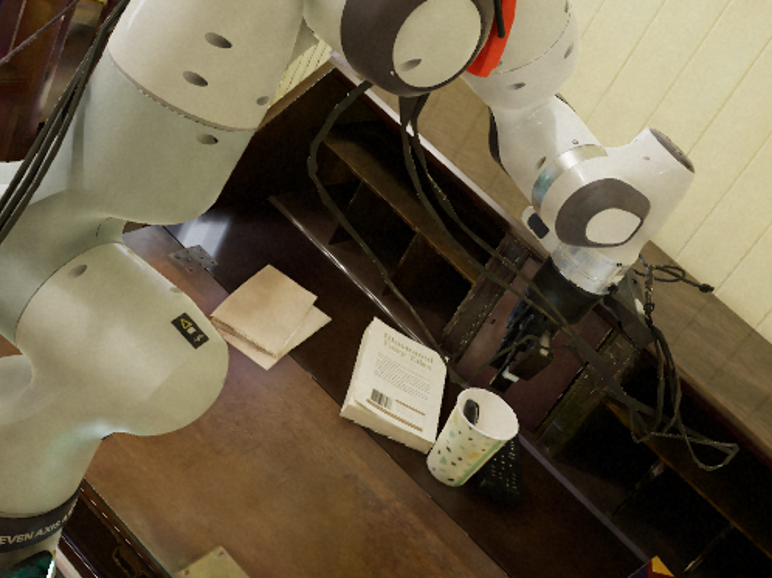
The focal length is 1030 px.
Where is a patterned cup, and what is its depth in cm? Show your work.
Position in the image: (450, 457)
Edge pixels: (429, 468), (503, 399)
Span in the image = sqrt((503 - 429)**2 + (468 - 399)**2) = 101 px
Real span ~ 13.1 cm
Distance = focal length * real span / span in the image = 1030 * 13.1 / 101 = 133.6 cm
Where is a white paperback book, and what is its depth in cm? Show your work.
Position in the image: (388, 395)
Edge pixels: (355, 365), (441, 404)
Span in the image = sqrt((441 - 355)**2 + (404 - 365)**2) = 94 px
Real span ~ 13.0 cm
Distance = focal length * real span / span in the image = 1030 * 13.0 / 94 = 142.4 cm
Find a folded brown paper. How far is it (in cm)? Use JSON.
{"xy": [267, 332], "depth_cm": 136.5}
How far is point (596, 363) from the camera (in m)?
1.132
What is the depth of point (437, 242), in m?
1.517
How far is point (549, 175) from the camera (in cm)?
103.0
